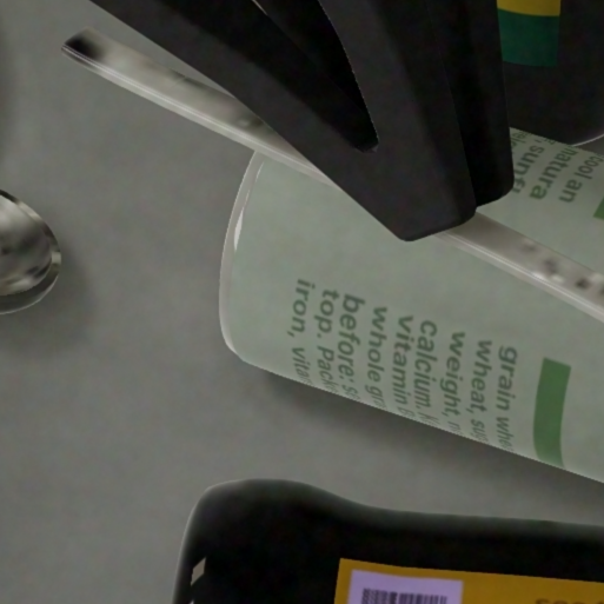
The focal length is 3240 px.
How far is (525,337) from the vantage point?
0.53 metres

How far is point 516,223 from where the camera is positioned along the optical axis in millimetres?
536

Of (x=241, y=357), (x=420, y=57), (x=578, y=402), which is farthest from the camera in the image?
(x=241, y=357)

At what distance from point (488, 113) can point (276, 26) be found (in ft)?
0.11

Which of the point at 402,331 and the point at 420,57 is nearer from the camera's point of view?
the point at 420,57

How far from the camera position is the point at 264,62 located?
44.9cm

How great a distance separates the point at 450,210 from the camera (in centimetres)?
44.4

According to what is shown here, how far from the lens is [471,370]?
539 mm

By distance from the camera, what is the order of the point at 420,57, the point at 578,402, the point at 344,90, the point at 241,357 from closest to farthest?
the point at 420,57, the point at 344,90, the point at 578,402, the point at 241,357

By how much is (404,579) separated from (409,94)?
0.08 meters

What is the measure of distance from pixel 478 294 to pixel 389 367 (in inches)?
0.88

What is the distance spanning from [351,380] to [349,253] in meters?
0.03

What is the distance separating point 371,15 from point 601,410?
125mm

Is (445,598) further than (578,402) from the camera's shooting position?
No

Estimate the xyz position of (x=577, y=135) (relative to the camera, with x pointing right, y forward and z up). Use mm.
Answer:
(53, 617, 32)

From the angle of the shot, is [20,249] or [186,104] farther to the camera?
[20,249]

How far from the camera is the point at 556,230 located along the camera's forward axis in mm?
535

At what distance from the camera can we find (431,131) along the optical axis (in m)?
0.44

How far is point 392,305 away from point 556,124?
0.283 feet

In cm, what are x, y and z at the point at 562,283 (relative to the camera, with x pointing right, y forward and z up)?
(3.6, 44.2, 0.3)

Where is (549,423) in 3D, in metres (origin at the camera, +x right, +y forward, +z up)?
(0.041, 0.539, -0.020)

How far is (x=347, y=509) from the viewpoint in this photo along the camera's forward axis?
1.598ft

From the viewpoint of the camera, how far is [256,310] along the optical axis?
21.75 inches
